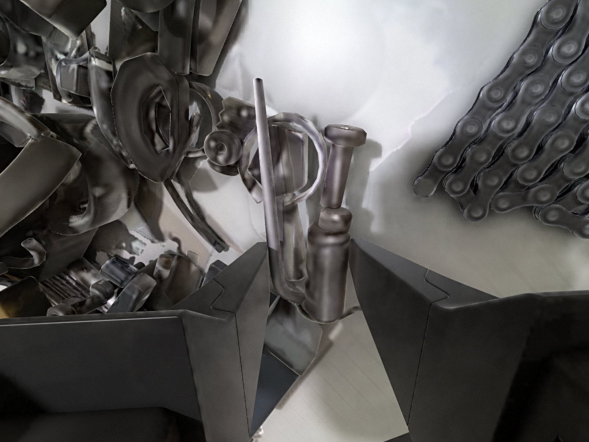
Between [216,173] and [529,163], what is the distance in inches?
5.03

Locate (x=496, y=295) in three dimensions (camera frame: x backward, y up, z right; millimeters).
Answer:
(-134, -32, 87)

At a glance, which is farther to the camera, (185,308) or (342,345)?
(342,345)

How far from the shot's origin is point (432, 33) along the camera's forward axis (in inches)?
4.33

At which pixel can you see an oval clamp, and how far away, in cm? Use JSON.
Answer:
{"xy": [134, 85], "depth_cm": 12.4}

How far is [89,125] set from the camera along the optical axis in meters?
0.139

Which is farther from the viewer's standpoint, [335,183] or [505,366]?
[335,183]

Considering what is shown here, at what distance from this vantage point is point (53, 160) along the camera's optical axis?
0.118 meters

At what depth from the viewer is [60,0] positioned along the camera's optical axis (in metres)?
0.095

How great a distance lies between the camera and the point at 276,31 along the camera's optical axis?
12.3cm

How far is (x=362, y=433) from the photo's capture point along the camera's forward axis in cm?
18.1

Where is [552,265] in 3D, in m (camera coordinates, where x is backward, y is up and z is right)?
(-0.124, -0.018, 0.104)

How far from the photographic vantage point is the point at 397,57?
0.115 meters

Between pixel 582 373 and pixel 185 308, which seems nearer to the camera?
pixel 582 373

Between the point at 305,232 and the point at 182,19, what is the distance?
9.8 cm

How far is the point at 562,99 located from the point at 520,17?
0.030 metres

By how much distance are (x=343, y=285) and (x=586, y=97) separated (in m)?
0.098

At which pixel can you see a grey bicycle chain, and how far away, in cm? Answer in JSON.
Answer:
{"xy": [524, 161], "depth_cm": 10.9}

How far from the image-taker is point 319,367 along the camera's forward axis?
17.4cm
